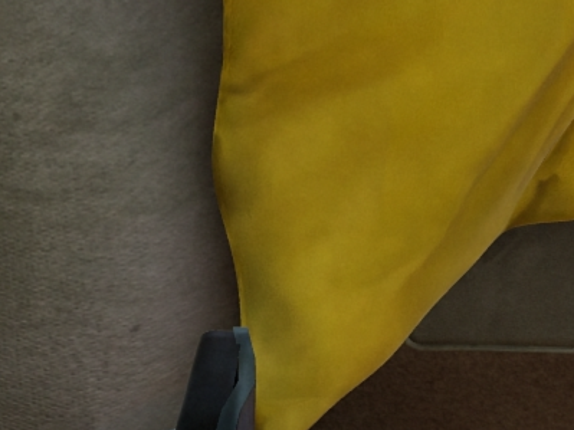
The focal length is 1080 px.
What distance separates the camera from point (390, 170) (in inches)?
21.76

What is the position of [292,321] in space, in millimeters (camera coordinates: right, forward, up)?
(3, 568, -56)

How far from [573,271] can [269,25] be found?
403 millimetres

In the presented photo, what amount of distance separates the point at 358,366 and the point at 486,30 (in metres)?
0.203

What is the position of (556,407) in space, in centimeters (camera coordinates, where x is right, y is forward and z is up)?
(34.0, 135.0, -24.3)

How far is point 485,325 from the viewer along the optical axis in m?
0.830

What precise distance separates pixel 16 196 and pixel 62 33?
0.088m

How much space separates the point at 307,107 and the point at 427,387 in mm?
893

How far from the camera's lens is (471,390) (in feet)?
4.443

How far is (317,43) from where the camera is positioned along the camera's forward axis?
1.664ft

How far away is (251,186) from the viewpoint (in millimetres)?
540

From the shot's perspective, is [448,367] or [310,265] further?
[448,367]

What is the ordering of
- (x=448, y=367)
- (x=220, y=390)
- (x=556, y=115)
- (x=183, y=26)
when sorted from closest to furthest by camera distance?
(x=220, y=390) < (x=183, y=26) < (x=556, y=115) < (x=448, y=367)

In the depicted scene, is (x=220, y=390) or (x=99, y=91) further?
(x=99, y=91)

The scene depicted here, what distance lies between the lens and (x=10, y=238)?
0.568 metres

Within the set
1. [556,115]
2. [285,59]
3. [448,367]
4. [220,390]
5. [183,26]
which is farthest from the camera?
[448,367]

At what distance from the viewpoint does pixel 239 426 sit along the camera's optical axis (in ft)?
0.431

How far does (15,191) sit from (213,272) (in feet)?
0.372

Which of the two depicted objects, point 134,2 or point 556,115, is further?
point 556,115

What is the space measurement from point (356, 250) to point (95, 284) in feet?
0.456

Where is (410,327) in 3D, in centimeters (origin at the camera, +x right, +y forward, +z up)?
(7.4, 64.4, -6.7)

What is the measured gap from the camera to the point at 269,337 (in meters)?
0.566

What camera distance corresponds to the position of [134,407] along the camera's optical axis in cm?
60.7
